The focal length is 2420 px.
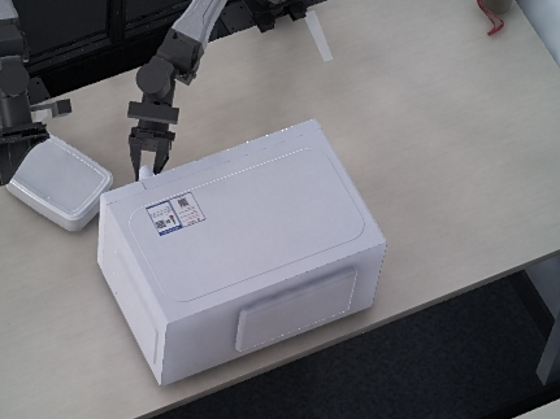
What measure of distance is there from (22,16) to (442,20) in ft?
2.784

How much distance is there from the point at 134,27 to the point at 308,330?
772mm

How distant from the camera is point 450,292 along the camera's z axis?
4576mm

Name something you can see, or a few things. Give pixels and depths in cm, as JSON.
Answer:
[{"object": "white microwave", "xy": [285, 269], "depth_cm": 427.2}, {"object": "white plastic container", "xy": [59, 218], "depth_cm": 454.8}]

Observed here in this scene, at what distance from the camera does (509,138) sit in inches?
187.97

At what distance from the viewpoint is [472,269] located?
4607mm

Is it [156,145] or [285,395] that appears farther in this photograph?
[285,395]

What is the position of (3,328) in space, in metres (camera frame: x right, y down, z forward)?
(-0.510, 0.220, 4.451)

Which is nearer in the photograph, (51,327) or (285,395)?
(51,327)

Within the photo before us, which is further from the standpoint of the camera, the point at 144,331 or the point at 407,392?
the point at 407,392

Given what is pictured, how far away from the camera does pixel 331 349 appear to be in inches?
210.46

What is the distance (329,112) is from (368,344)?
30.51 inches

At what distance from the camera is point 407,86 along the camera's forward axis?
4819 millimetres

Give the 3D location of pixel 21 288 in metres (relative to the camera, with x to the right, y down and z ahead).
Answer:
(-0.481, 0.148, 4.499)

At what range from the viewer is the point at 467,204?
184.40 inches

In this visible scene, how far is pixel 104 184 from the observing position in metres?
4.555

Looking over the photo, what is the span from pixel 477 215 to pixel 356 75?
0.390 meters

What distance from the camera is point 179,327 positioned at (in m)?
4.229
